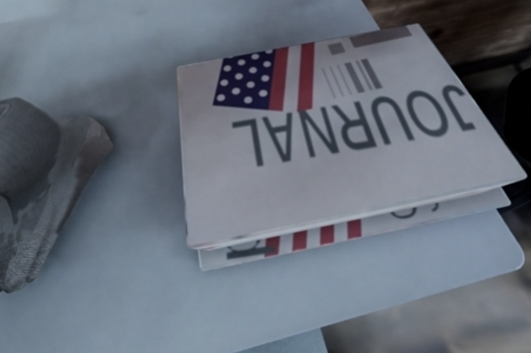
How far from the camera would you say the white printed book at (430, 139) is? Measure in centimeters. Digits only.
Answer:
12.8
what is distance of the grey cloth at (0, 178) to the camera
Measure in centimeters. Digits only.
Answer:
14.7
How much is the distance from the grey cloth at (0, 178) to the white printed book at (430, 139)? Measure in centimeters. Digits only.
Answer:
25.4
